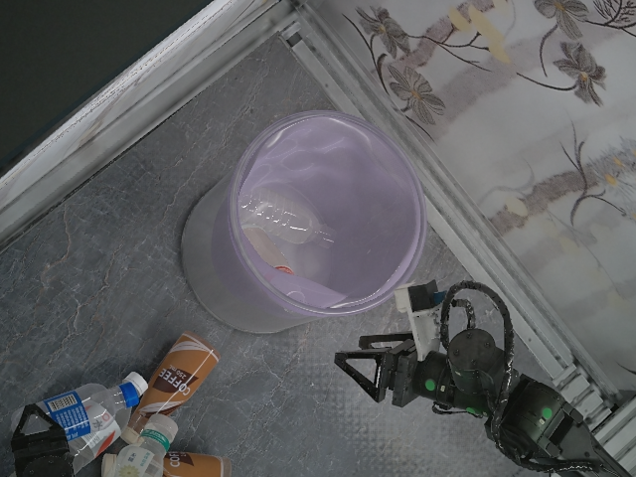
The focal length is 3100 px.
Query: distance from camera to pixel [137, 87]?
Result: approximately 13.2 feet
Query: distance from camera to the clear plastic bottle at pixel [251, 204]?
Result: approximately 13.4 feet
Query: distance from camera to the purple container at pixel [372, 257]?
Result: approximately 13.0 feet
Query: distance from camera to the brown coffee bottle at pixel [174, 387]?
Result: approximately 13.2 feet
Query: distance from camera to pixel [286, 377]?
Result: approximately 13.6 feet
